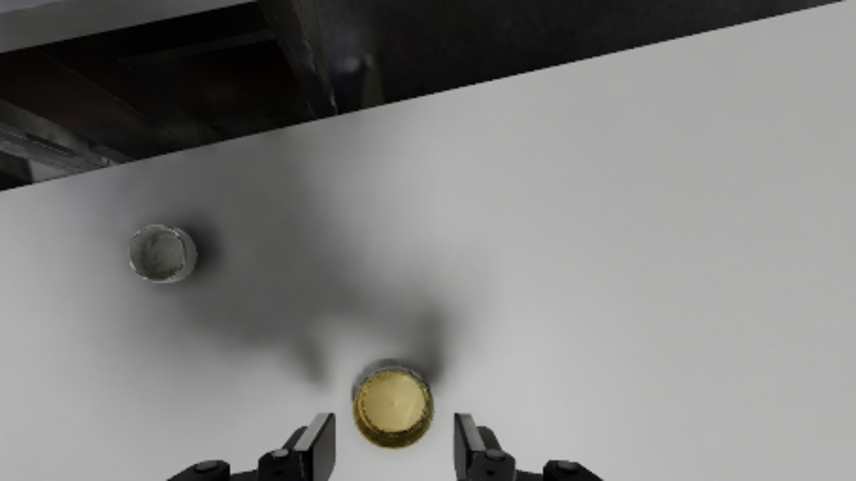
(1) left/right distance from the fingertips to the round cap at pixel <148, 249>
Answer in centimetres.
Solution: left: 12.6
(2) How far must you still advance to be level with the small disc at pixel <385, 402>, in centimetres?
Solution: 4.1
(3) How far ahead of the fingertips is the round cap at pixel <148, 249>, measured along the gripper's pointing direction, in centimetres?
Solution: 3.9
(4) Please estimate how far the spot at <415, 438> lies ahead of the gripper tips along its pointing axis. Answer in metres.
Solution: 0.033
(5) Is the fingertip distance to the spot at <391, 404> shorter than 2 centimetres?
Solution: No.
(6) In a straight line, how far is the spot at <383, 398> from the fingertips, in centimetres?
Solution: 4.2
